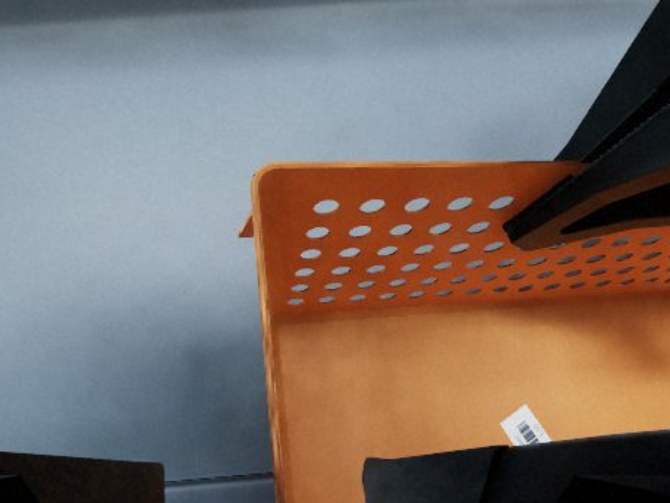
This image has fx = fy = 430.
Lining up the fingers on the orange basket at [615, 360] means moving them 0.183 m to the right and 0.004 m up.
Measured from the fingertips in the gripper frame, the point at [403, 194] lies 0.040 m to the right, 0.071 m up and 0.044 m forward.
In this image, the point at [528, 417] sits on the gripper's right.
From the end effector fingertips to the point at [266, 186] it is 0.077 m.
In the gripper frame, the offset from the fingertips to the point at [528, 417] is 0.125 m to the right, 0.022 m down and 0.133 m forward.
